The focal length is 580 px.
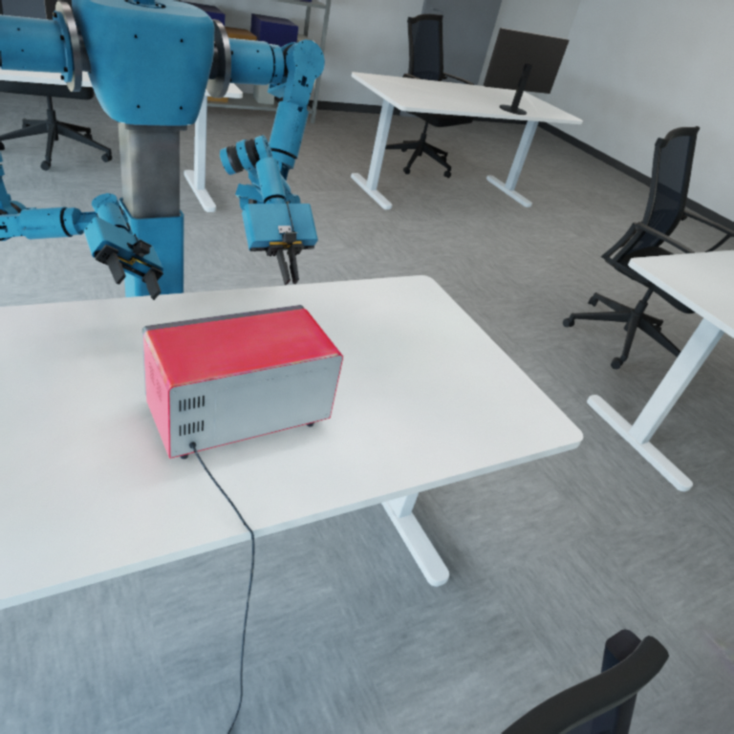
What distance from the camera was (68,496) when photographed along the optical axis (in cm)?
98.1

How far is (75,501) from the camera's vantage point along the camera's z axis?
0.976m

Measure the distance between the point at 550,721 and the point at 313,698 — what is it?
1.174m

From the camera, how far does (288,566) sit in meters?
1.767

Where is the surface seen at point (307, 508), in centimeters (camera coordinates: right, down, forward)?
(-10.9, 26.0, 105.7)

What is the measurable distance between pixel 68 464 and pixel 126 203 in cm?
83.0

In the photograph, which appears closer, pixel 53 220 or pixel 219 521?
pixel 219 521

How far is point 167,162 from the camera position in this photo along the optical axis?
4.887 feet

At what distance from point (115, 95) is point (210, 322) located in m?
0.630

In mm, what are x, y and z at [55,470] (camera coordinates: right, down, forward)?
(-548, 183, 1016)

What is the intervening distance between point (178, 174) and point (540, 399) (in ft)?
3.641

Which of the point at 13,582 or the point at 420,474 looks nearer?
the point at 13,582

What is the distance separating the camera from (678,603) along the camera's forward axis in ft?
6.371

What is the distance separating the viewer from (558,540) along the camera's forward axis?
2054mm

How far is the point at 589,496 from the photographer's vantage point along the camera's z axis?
2257mm

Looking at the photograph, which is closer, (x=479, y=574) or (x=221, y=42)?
(x=221, y=42)

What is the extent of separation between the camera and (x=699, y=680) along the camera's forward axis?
1736mm

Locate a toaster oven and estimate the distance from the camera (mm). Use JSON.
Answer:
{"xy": [275, 364], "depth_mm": 1044}
